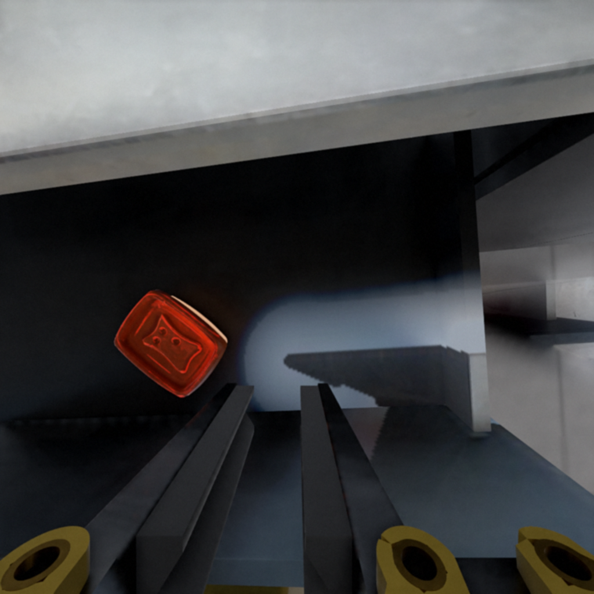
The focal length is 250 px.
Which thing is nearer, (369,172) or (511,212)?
(369,172)

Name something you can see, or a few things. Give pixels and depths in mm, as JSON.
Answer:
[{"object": "orange plastic lid", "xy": [175, 356], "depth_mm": 276}]

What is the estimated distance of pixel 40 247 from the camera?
32.5 cm

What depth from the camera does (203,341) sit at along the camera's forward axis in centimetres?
27.4

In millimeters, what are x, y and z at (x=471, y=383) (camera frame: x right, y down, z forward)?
(158, 78, 228)

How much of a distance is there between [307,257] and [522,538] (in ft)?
0.885

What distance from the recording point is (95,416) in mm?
325

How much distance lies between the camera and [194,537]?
5.3 centimetres

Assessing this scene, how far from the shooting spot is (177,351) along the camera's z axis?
0.275 meters

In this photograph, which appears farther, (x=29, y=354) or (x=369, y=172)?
(x=29, y=354)

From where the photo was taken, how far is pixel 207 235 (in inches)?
11.92

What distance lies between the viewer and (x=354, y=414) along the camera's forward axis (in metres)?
0.279

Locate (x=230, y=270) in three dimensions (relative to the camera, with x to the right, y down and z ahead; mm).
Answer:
(-80, -32, 301)

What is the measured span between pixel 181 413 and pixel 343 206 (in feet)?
1.044

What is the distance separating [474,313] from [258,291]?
220 millimetres

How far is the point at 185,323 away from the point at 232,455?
219 mm

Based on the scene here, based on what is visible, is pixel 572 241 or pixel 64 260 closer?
pixel 64 260

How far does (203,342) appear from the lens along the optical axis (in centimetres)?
27.4
